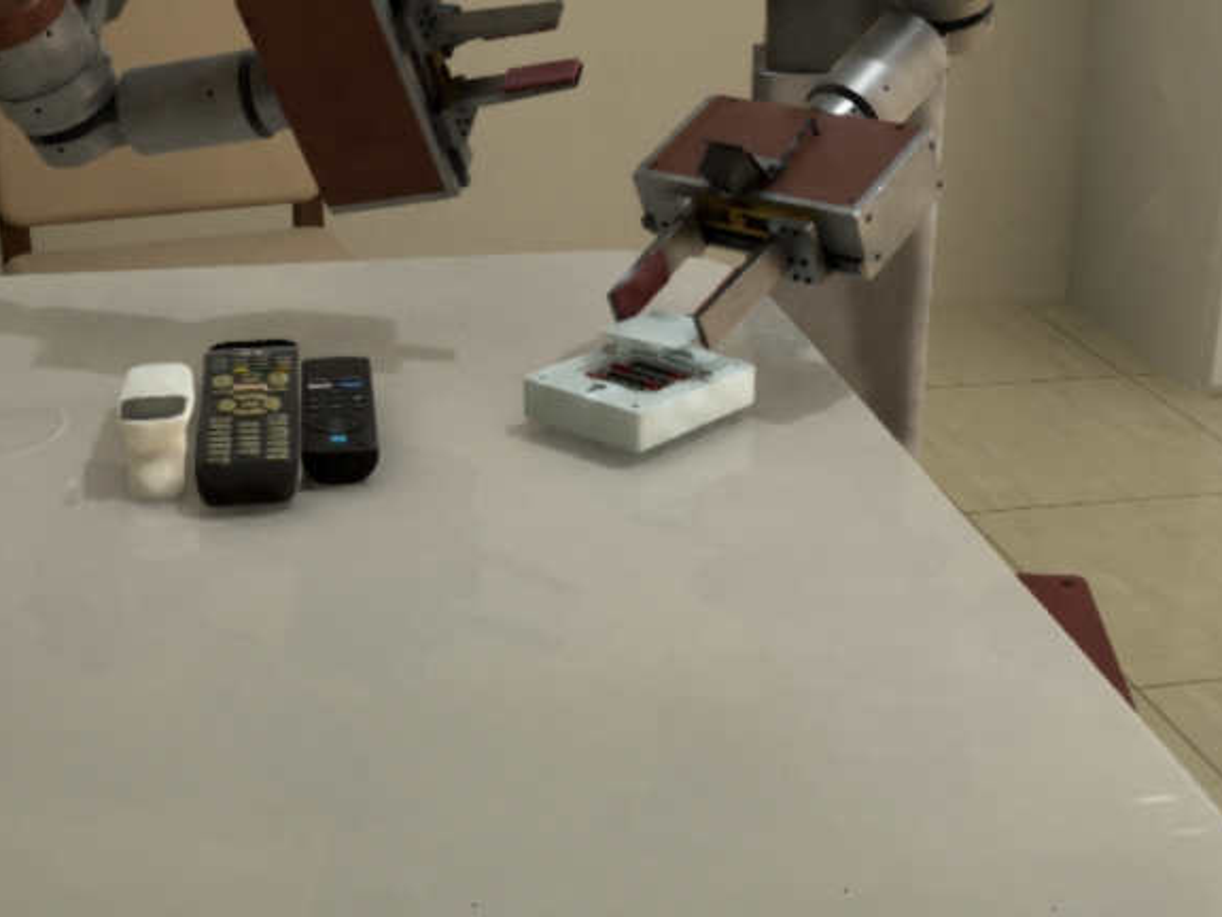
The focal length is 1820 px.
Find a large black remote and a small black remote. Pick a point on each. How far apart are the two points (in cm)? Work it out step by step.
Large black remote: at (266, 408), depth ≈ 92.5 cm
Small black remote: at (334, 381), depth ≈ 97.4 cm
Difference across the image ≈ 3.0 cm
Depth difference = 97.4 − 92.5 = 4.9 cm
Total distance = √(difference across the image² + depth difference²) = √(3.0² + 4.9²) = 5.7 cm
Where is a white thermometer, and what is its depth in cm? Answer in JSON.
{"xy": [151, 448], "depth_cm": 87.0}
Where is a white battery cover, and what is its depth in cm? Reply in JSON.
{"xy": [654, 321], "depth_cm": 98.3}
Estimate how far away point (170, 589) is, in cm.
78.3
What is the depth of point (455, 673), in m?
0.718
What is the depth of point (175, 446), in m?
0.874
